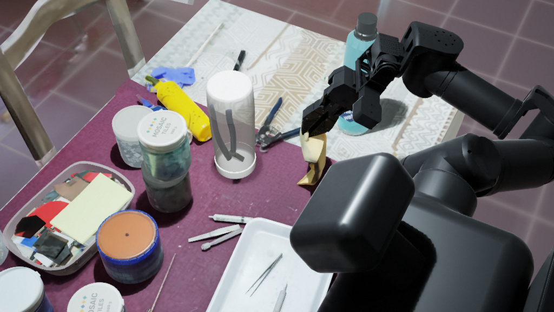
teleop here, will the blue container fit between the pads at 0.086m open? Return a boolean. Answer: false
